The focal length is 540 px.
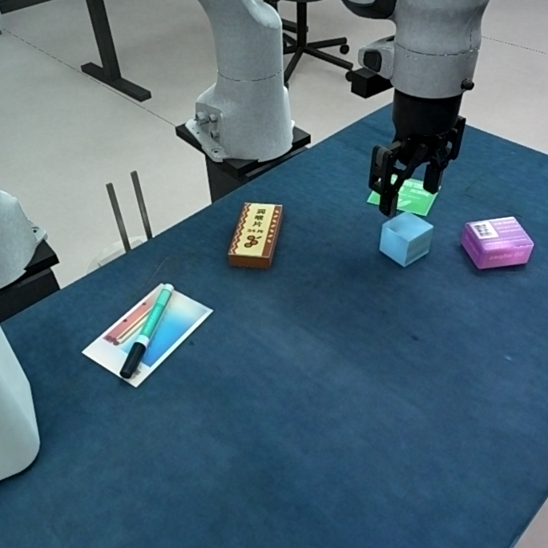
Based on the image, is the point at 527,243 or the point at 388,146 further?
the point at 527,243

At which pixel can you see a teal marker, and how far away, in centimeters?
(166, 294), 70.8 centimeters

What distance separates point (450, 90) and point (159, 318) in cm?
42.9

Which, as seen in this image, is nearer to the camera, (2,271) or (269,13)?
(2,271)

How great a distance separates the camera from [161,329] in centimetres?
68.4

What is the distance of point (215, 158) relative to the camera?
95.3 centimetres

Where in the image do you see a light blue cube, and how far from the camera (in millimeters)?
(396, 239), 740 millimeters

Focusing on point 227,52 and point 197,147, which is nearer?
point 227,52

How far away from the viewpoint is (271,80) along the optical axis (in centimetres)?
87.9

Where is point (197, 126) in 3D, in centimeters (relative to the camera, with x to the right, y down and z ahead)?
(-14.7, -28.2, 103.4)

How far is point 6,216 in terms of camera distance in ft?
2.39

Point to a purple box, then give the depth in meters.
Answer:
[510,235], 0.740 meters

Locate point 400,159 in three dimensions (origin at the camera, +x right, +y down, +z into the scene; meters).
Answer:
(0.152, -0.139, 0.655)

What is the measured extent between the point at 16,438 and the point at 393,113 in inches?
20.81

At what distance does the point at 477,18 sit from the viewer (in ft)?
1.74

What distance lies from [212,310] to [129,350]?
0.12 meters

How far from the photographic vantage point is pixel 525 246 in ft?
2.39

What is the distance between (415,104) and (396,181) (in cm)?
9.8

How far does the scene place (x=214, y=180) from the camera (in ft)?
3.45

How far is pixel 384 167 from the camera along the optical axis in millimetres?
626
